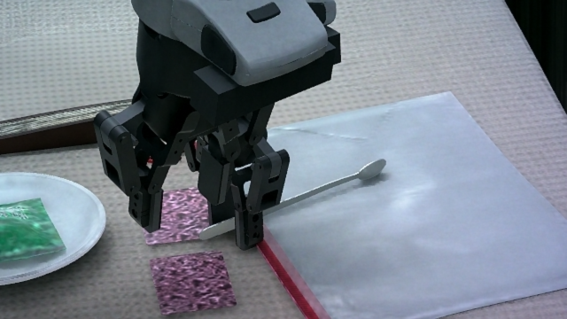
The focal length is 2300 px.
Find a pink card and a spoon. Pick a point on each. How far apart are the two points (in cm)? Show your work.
Pink card: pixel (182, 284), depth ~ 179.0 cm
Spoon: pixel (368, 171), depth ~ 191.2 cm
Gap in the image plane ~ 17.3 cm
Depth gap = 191.2 - 179.0 = 12.2 cm
Total distance = sqrt(gap in the image plane**2 + depth gap**2) = sqrt(17.3**2 + 12.2**2) = 21.2 cm
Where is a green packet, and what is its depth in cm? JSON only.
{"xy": [42, 237], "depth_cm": 184.0}
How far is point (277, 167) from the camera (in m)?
1.76
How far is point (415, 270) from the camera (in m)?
1.79
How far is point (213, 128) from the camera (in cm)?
148.9
